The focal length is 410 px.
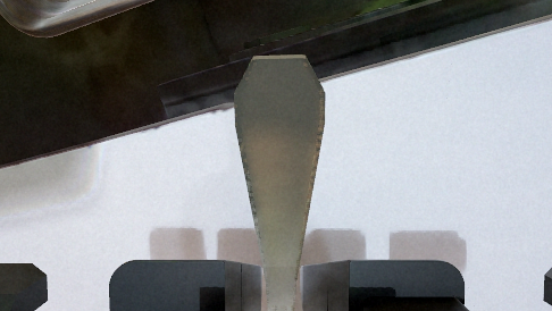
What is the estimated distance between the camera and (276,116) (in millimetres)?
81

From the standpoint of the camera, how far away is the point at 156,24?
2.932 feet

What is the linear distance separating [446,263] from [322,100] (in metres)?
0.056

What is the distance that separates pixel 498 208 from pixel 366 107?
0.293 ft

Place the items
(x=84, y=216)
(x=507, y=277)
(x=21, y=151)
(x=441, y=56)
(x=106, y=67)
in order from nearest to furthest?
(x=441, y=56) → (x=507, y=277) → (x=84, y=216) → (x=21, y=151) → (x=106, y=67)

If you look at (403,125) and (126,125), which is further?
(126,125)

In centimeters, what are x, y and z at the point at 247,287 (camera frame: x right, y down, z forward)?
(-0.9, 4.2, 13.0)

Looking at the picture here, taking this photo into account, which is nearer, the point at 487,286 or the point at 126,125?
the point at 487,286

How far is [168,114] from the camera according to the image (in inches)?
17.68

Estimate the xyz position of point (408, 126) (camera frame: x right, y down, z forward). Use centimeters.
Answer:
(7.1, -1.5, 22.0)

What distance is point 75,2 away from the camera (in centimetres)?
24.4

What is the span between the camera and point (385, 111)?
220 mm

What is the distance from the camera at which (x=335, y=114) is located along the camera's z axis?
0.228m

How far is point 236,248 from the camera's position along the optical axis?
277 millimetres

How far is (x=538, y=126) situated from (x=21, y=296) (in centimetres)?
22.2

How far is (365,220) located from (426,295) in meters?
0.144

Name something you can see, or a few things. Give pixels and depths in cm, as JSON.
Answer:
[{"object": "metal spatula", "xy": [284, 125], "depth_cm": 8.3}]

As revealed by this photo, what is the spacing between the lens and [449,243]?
9.32 inches
